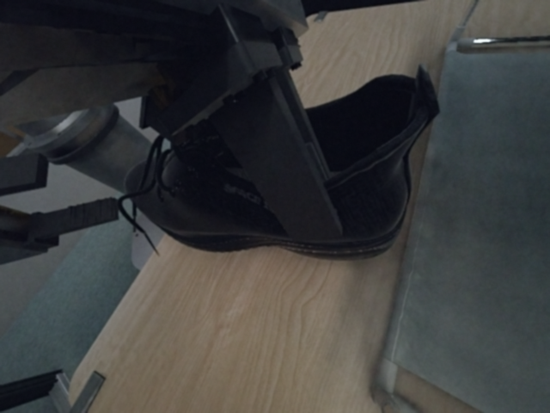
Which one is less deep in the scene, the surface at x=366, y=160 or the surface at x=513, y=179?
The surface at x=366, y=160, it seems.
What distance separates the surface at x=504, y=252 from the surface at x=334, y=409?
The distance is about 7.8 in.
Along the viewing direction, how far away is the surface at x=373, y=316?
Roughly 6.7 in from the viewpoint.
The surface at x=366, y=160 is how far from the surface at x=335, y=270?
Straight line: 6.0 in.
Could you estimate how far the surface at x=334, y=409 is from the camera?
The surface at x=334, y=409 sits about 5.9 in away.
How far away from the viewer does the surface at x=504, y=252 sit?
Roughly 6.4 in from the viewpoint.
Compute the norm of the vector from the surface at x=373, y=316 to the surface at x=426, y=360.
~1.7 in
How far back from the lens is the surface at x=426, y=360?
Close to 5.7 in.
